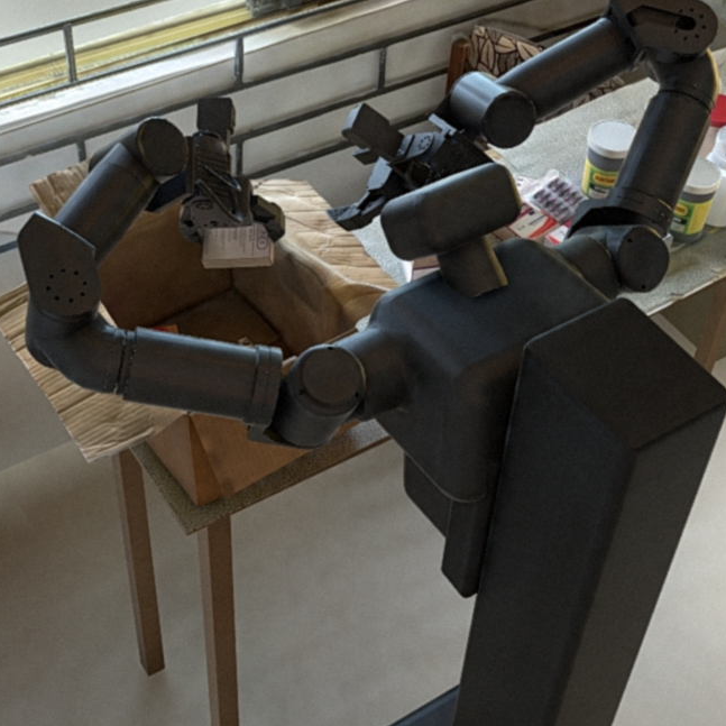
Q: camera to the capsule blister pack located at 547,191 distance pls
Give it in meters. Round it. Return JSON.
A: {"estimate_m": 2.4}
Q: Can you measure the capsule blister pack located at 547,191 to the point at 566,723? Give it in meters. Round it. Return JSON.
A: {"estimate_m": 1.0}
Q: What's the distance from my viewpoint to the point at 457,259? Give it in meters. Round it. Return JSON.
A: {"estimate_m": 1.6}
Q: Give the depth of the point at 585,55 relative to the camera. Give it in meters. Round it. Return JSON.
A: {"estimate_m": 1.8}
Q: Estimate how far the point at 585,55 lies from the point at 457,259 in the physical scene. Give it in meters. Round it. Return JSON.
A: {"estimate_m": 0.4}
Q: Which object lies further away from the lens, the point at 633,232 or the point at 223,691? Return JSON.
A: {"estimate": "point at 223,691"}
Q: Depth of the point at 692,388 from the viewer? Give it in meters. Round it. Return JSON.
A: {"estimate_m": 1.4}
